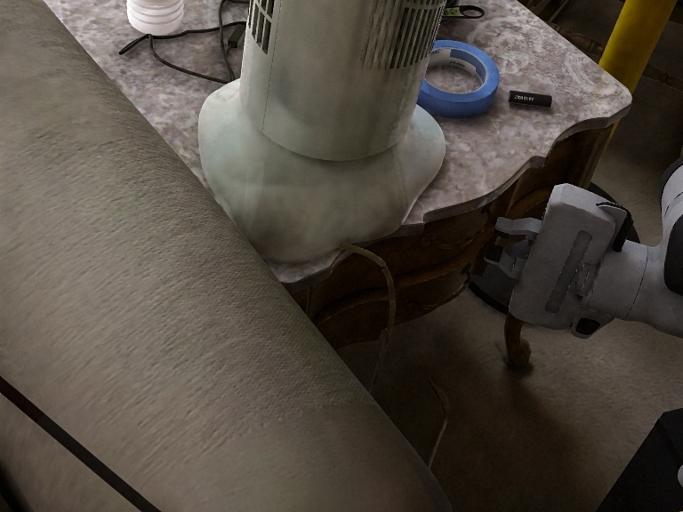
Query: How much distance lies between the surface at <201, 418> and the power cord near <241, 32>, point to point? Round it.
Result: Approximately 59 centimeters
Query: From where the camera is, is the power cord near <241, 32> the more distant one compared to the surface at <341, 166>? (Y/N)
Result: Y
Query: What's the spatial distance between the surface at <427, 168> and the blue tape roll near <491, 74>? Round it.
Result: Approximately 18 centimeters
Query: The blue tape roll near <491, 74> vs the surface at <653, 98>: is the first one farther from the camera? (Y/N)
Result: N
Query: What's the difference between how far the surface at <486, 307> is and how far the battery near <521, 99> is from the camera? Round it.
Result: Approximately 52 centimeters
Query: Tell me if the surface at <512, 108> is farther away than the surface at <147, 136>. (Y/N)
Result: Y
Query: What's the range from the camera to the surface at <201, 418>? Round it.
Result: Approximately 74 centimeters
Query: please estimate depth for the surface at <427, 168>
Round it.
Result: Approximately 107 centimeters
